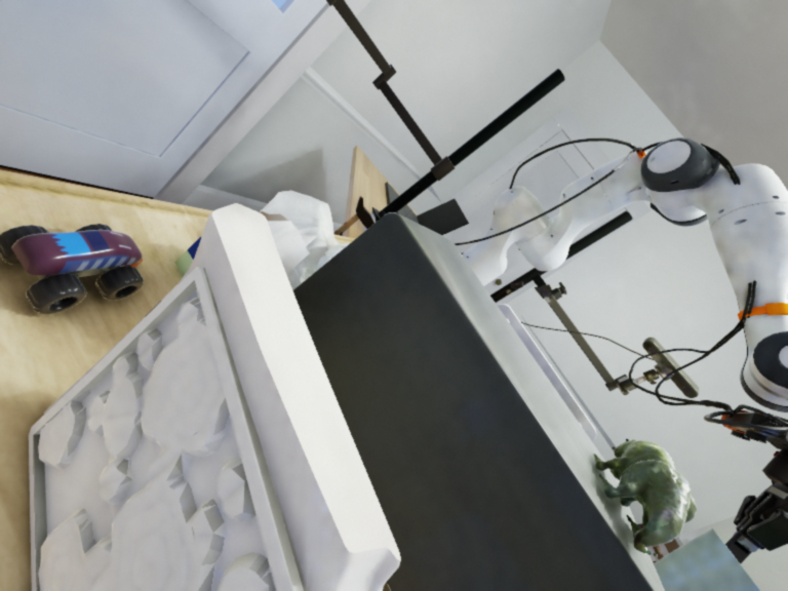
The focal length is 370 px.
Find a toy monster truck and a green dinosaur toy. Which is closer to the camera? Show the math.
Toy monster truck: at (55, 255), depth: about 22.8 cm
Green dinosaur toy: at (662, 488), depth: about 27.4 cm
Compare the depths: 22.8 < 27.4
Answer: toy monster truck
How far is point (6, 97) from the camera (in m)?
1.077
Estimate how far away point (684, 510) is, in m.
0.260
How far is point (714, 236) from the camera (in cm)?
66.8
